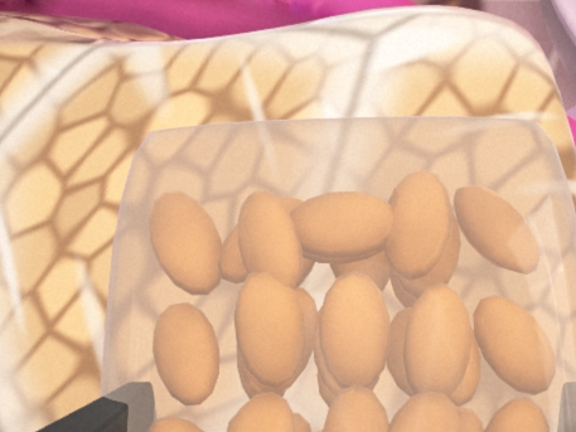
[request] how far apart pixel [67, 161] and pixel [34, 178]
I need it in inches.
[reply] 0.3
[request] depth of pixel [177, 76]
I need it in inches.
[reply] 7.5
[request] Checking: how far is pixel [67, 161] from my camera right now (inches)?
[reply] 7.5
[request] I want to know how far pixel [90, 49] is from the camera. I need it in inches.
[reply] 7.9
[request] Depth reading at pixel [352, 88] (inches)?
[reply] 7.0
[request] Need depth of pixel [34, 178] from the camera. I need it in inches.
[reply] 7.5
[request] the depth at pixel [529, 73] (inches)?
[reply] 7.0
